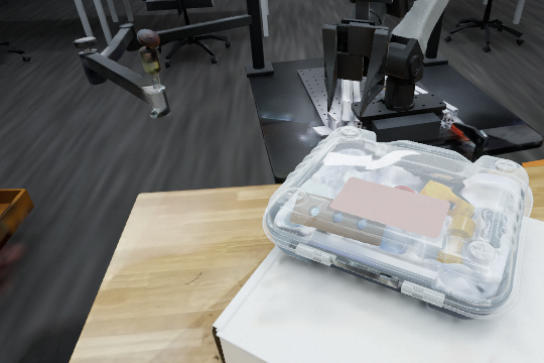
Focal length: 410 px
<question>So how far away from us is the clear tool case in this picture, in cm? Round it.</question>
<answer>42</answer>
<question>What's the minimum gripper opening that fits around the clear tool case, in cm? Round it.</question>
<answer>27</answer>
